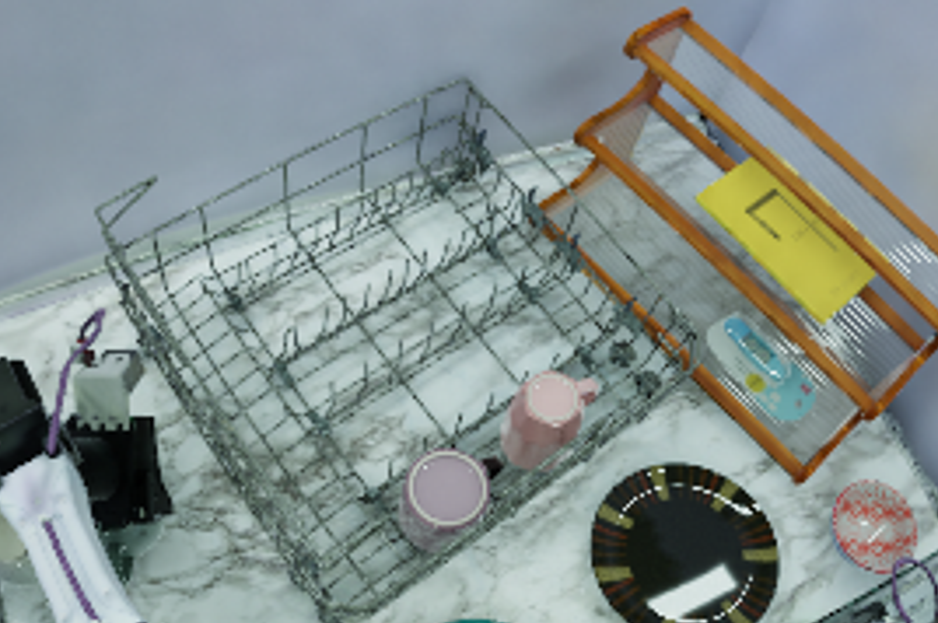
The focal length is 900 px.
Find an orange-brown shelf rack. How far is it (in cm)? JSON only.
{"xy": [656, 155], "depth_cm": 109.3}
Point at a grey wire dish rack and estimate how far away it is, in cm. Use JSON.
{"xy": [677, 320], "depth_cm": 99.8}
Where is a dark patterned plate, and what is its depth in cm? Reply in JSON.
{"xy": [694, 561], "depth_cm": 100.8}
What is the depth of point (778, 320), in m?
1.01
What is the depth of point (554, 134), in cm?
127.1
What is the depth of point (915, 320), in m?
1.15
